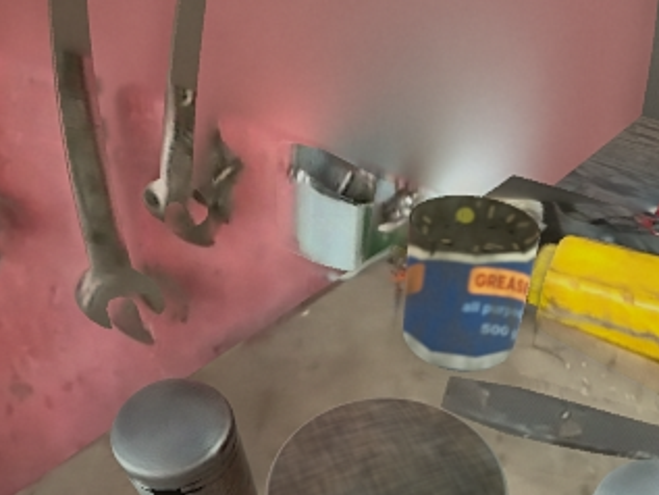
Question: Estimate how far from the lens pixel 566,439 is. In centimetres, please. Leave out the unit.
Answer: 21.9

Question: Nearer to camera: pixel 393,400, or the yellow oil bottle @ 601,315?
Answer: pixel 393,400

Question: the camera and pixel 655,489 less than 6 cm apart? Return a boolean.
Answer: false

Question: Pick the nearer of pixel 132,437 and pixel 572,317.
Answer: pixel 132,437

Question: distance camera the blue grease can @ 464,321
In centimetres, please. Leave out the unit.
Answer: 27.6

